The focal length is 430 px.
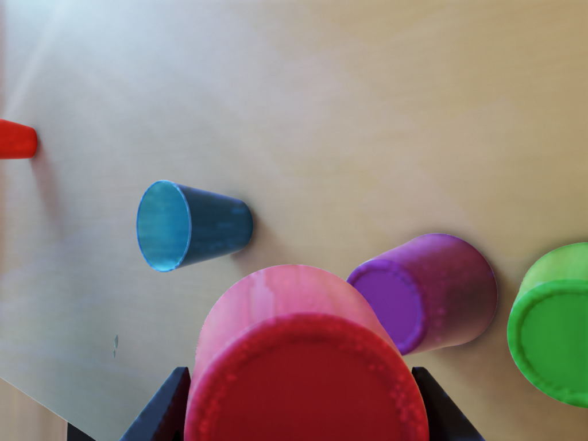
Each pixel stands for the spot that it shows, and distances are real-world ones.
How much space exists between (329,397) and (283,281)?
0.050 meters

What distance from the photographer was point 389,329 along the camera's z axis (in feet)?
0.753

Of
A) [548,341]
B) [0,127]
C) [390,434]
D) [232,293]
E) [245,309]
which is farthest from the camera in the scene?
[0,127]

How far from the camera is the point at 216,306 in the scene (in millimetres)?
165

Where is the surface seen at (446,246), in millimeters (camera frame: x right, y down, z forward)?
(94, 16, 268)

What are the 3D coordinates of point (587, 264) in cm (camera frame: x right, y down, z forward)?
(13.4, 2.0, 19.8)

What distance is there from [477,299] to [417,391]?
180mm

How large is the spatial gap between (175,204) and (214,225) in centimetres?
6.2

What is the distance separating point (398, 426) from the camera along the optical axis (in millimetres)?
92

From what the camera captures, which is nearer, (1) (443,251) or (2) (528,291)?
(2) (528,291)

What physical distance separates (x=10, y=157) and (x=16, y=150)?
0.061ft

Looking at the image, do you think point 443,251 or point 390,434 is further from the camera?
point 443,251

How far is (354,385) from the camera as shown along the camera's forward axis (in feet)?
0.304

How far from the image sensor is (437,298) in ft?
0.732

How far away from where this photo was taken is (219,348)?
0.096 meters

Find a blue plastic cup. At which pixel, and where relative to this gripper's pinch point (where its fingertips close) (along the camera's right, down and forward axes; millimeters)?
(219, 231), offset (-65, -35, 244)

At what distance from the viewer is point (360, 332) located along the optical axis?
9.4 centimetres

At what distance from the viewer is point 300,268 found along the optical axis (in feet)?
0.550
